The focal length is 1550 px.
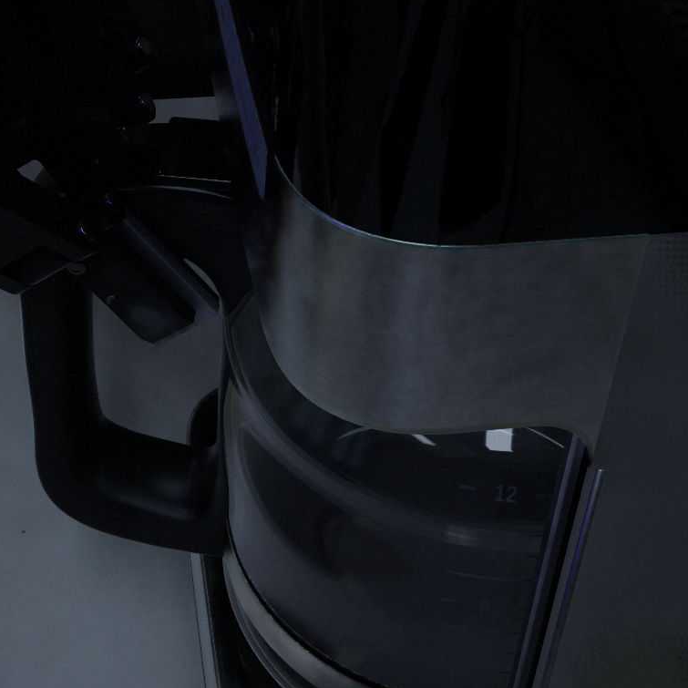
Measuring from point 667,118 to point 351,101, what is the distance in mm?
50

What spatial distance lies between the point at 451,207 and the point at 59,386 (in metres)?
0.201

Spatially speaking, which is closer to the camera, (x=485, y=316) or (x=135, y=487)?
(x=485, y=316)

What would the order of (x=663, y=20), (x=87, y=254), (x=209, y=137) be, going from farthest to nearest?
(x=209, y=137) → (x=87, y=254) → (x=663, y=20)

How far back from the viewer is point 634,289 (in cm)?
26.7

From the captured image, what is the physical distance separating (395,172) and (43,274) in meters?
0.135

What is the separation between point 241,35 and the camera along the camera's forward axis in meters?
0.294

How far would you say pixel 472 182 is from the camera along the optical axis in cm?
24.4

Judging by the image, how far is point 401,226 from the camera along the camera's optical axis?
0.823ft

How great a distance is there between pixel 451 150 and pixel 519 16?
0.082 feet

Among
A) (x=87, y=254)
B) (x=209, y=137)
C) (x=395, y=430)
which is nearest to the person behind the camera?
(x=395, y=430)

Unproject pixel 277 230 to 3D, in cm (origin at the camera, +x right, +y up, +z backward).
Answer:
(-1.2, 2.0, -27.4)

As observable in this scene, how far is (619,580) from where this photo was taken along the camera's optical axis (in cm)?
32.4

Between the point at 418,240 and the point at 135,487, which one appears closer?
the point at 418,240

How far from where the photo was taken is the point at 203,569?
483 mm

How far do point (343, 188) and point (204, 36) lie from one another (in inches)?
5.22

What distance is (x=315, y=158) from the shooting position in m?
0.252

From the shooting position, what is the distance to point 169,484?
45.9 centimetres

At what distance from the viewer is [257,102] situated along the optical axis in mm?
277

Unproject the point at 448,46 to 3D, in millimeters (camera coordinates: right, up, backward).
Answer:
(15, 44, -227)

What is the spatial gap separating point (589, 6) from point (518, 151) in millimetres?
26

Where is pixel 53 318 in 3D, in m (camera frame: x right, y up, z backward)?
(-0.076, 0.007, -0.404)

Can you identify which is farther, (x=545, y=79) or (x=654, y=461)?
(x=654, y=461)
